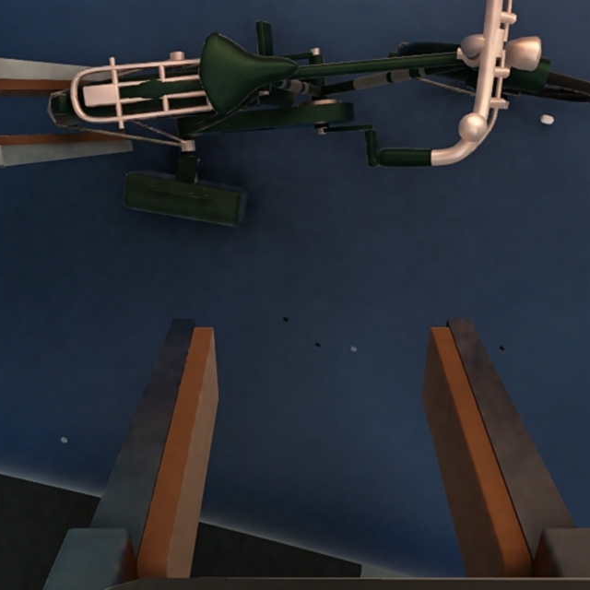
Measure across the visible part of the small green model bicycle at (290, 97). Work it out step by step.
True span ≈ 14.8 cm
Edge pixels: (51, 119), (561, 74)
Span in the image = √((561 − 51)² + (119 − 74)²) = 512 px
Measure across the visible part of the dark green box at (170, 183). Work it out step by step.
True span ≈ 4.5 cm
Edge pixels: (126, 176), (247, 197)
Span in the image = √((247 − 126)² + (197 − 176)²) = 123 px
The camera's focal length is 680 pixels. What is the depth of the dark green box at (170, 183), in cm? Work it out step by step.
Depth = focal length × true span / span in the image = 680 × 4.5 / 123 = 24.9 cm
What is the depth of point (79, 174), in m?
0.267
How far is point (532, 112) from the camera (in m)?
0.264
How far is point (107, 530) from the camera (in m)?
0.067
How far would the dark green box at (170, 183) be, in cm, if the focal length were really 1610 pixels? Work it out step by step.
Depth = focal length × true span / span in the image = 1610 × 4.5 / 123 = 58.9 cm
